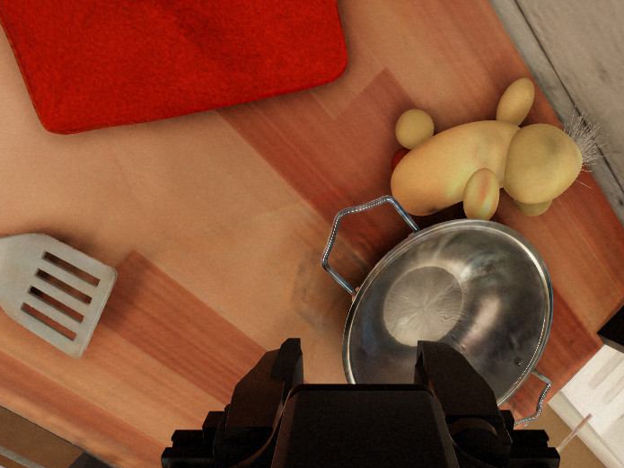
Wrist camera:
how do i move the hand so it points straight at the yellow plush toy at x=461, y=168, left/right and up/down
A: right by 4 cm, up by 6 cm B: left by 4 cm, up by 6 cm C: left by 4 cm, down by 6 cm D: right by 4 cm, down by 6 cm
A

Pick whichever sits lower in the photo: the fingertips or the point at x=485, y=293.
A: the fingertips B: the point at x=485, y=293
A

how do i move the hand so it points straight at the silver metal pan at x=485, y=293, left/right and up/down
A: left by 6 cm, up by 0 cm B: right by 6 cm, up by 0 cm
B

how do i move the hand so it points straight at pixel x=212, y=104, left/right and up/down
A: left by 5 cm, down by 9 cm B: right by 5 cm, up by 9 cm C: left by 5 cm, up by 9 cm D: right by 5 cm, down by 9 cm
C

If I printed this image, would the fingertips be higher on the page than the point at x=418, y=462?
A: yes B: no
A

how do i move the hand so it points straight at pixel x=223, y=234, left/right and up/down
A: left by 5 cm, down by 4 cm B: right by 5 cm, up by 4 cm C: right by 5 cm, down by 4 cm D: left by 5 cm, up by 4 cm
D

